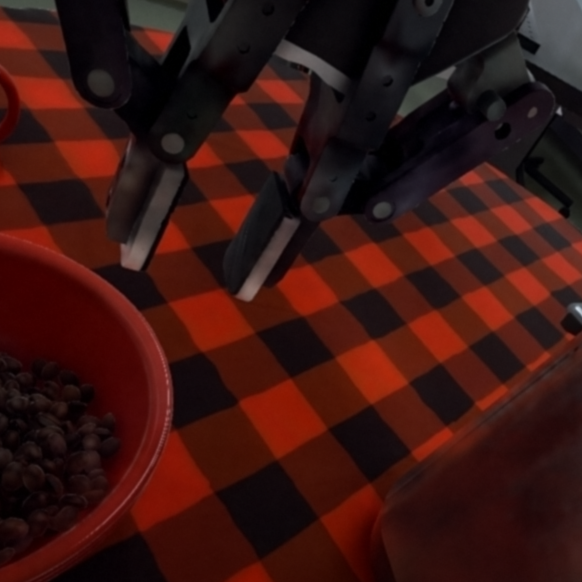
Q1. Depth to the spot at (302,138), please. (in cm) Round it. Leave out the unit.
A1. 18

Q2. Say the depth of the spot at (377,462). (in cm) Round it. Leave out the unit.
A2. 33

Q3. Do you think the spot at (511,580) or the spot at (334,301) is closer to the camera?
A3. spot at (511,580)

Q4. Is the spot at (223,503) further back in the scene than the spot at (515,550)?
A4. yep

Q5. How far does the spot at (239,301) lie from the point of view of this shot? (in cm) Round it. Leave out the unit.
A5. 39

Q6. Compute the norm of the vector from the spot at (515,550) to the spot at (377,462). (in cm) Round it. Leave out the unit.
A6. 14

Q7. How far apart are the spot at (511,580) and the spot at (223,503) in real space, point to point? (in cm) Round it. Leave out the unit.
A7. 14

